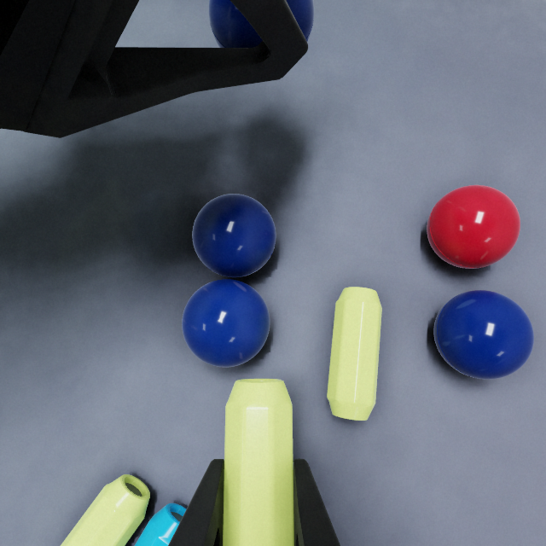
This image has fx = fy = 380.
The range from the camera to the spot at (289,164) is 18.5 cm.
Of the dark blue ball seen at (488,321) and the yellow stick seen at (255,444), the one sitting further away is the dark blue ball.
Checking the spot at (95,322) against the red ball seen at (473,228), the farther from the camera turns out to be the spot at (95,322).
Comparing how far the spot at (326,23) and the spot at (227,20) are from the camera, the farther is the spot at (326,23).
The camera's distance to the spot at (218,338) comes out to 13.5 cm.
